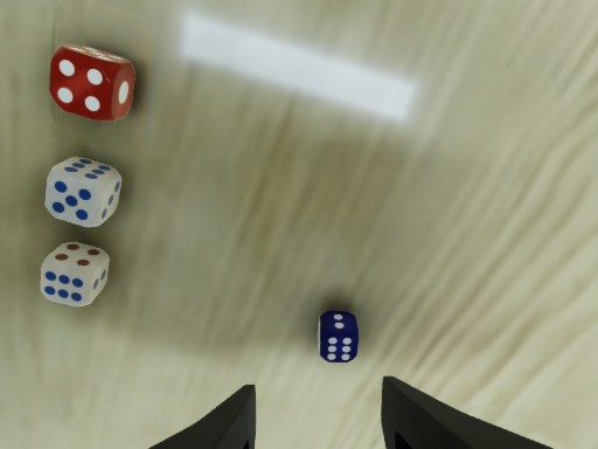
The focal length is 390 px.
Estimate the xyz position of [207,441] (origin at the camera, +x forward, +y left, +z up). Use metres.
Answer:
(0.065, 0.015, -0.036)

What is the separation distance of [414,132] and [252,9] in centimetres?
5.2

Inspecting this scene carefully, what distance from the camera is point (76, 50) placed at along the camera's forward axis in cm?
8.5

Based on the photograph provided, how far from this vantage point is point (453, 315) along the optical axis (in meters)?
0.131

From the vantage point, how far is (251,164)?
10.9 cm

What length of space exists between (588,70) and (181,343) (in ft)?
0.479

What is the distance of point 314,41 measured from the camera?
3.76 inches

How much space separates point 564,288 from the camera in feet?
0.413

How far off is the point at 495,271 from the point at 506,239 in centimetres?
1.2

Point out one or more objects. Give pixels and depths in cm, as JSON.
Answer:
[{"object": "white die", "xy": [96, 201], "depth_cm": 9.9}, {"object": "red die", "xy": [94, 70], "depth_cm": 8.5}, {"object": "blue die", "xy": [346, 338], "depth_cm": 11.9}]

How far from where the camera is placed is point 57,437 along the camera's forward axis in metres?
0.158

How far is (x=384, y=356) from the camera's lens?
13.9cm

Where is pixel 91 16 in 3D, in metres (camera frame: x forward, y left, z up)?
(0.094, 0.050, 0.050)

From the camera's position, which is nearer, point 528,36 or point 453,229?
point 528,36

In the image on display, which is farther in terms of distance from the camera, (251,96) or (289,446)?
(289,446)

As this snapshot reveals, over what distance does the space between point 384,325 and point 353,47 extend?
89mm

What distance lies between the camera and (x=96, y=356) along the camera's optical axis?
0.139m

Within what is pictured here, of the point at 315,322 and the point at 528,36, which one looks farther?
the point at 315,322
